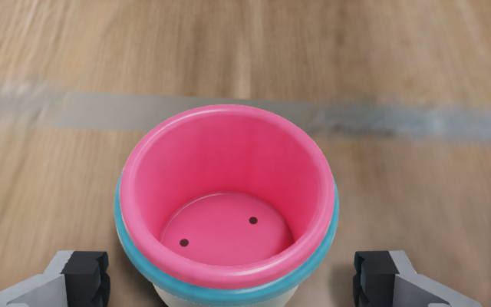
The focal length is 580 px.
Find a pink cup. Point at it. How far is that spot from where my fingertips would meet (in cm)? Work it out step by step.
Where the fingertips would meet: at (231, 269), depth ≈ 18.5 cm
Pink cup: at (237, 207), depth ≈ 20.9 cm
Forward = object depth − fingertip depth = 20.9 − 18.5 = 2.4 cm
Right of the fingertips ≈ 0.2 cm
Down from the fingertips ≈ -1.7 cm
Straight-line distance = √(forward² + right² + down²) = √(2.4² + 0.2² + (-1.7)²) = 2.9 cm
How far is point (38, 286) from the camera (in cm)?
15.7
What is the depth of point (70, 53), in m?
0.265
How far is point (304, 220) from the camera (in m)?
0.186
